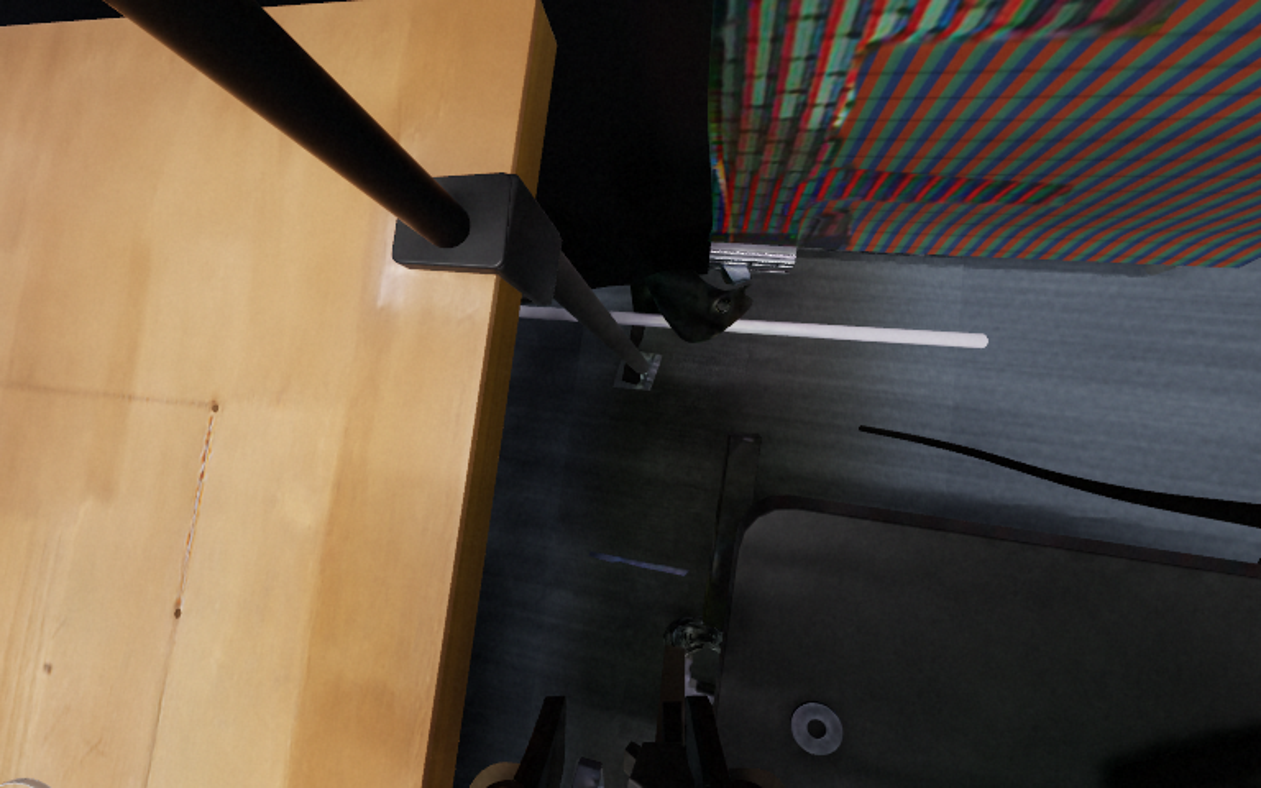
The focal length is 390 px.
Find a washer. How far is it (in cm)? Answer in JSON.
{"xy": [831, 742], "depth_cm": 15.3}
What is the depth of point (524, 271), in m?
0.187
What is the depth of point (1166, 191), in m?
0.572
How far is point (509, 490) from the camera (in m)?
1.074
